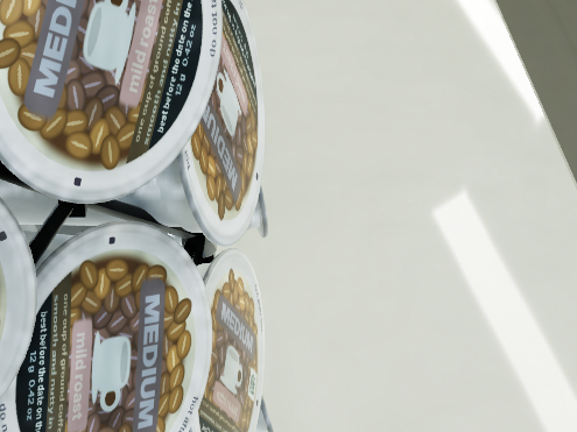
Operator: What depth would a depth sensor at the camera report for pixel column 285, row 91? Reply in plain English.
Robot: 52.9 cm or so.
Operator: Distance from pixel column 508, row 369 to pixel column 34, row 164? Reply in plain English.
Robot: Around 24.6 cm.
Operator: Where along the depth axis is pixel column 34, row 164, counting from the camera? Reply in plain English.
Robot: Around 18.0 cm.
